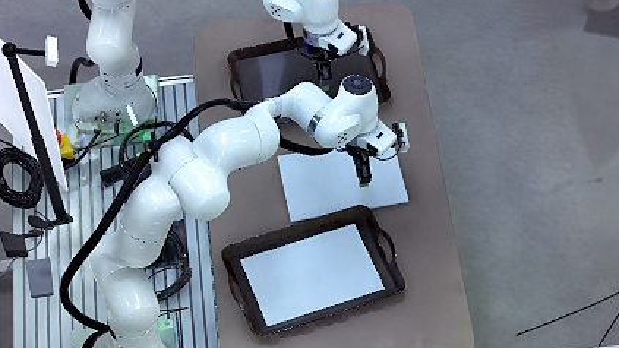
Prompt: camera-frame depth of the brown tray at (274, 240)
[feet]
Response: 14.3 ft

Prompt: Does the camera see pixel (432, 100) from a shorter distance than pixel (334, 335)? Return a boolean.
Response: false

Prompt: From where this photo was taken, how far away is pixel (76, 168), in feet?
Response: 15.6 ft

